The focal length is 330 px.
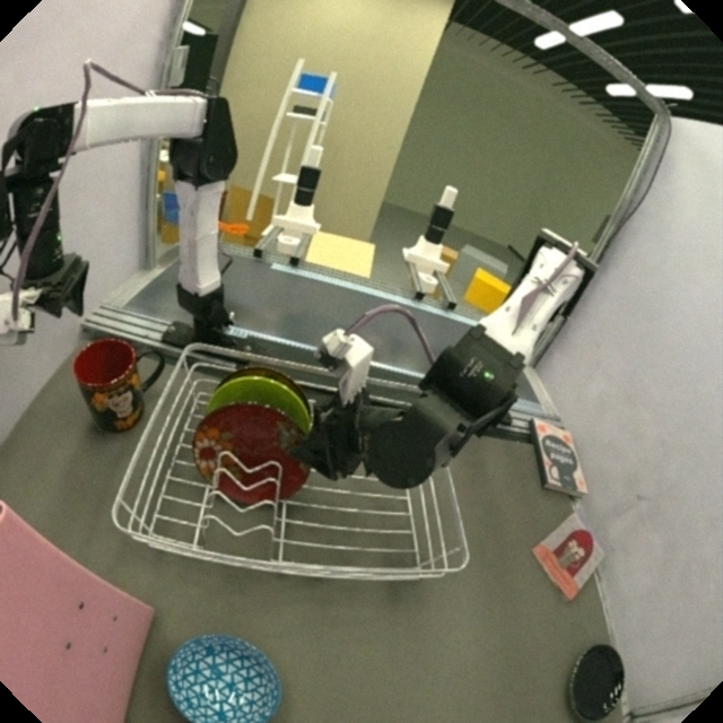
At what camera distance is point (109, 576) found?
0.881 feet

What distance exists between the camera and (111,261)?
0.626 metres

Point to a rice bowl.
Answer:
(217,685)

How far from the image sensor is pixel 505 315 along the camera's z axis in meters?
0.315

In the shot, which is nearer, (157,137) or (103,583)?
(103,583)

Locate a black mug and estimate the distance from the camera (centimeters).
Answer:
(109, 395), 37.3 centimeters

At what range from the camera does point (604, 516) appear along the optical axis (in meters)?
0.559

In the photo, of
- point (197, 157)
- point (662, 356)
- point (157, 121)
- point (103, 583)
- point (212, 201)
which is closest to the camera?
point (103, 583)

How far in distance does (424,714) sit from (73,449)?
624 mm

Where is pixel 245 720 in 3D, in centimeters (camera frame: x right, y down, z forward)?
(-11.9, 36.7, 18.0)

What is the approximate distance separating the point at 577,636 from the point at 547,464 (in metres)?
0.376

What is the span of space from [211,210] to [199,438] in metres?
0.332

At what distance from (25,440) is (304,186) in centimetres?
117.1

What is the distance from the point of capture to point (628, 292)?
25.45 inches

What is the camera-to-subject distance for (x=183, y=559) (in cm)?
33.0

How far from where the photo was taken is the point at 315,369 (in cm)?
51.4

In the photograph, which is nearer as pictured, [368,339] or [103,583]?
[103,583]

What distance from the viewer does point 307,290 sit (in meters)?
0.945

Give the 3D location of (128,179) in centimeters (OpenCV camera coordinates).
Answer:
(-55.8, -43.6, 57.2)

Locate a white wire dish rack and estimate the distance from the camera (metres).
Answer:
[345,571], 0.290 metres
